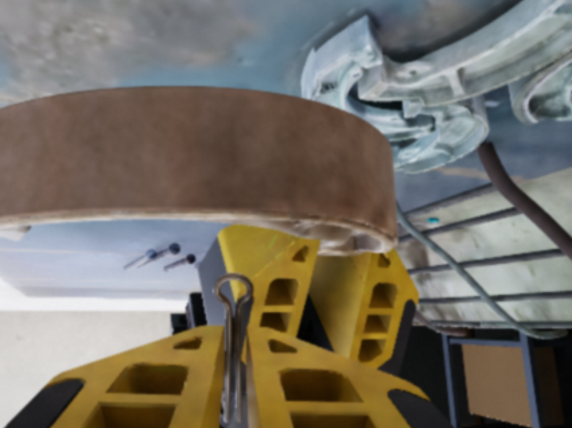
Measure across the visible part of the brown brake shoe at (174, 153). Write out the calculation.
True size ~ 2.5 cm
Opposite edges: (172, 219), (178, 86)
Size in the image = sqrt((178 - 172)**2 + (219 - 86)**2) = 133 px
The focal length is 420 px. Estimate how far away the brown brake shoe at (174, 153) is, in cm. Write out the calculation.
Distance from the camera = focal length * true size / size in the image = 420 * 2.5 / 133 = 7.9 cm
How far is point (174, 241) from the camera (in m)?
0.783
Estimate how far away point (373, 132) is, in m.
0.097
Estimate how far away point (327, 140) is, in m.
0.086
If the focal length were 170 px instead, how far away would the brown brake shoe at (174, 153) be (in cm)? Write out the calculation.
Distance from the camera = focal length * true size / size in the image = 170 * 2.5 / 133 = 3.2 cm
